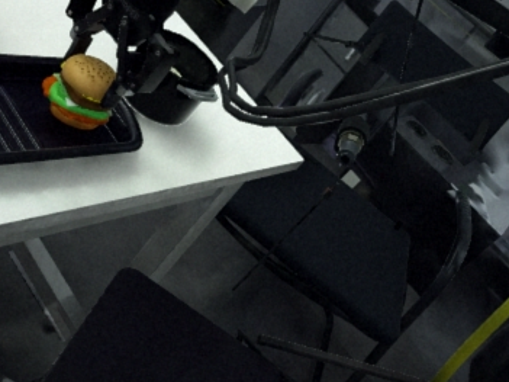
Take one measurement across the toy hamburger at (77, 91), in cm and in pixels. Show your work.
Physical span ≈ 7.7 cm
Endpoints: (73, 126), (82, 53)
Apparent span = √((82 - 73)² + (126 - 53)²) = 74 px
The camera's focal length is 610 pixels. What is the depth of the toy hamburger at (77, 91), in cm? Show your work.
Distance from the camera = focal length × physical span / apparent span = 610 × 7.7 / 74 = 63.5 cm
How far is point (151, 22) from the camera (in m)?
0.601
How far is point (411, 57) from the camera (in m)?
1.693
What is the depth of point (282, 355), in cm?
177.4
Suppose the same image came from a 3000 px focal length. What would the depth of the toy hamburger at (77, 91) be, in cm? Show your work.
Distance from the camera = focal length × physical span / apparent span = 3000 × 7.7 / 74 = 312.2 cm
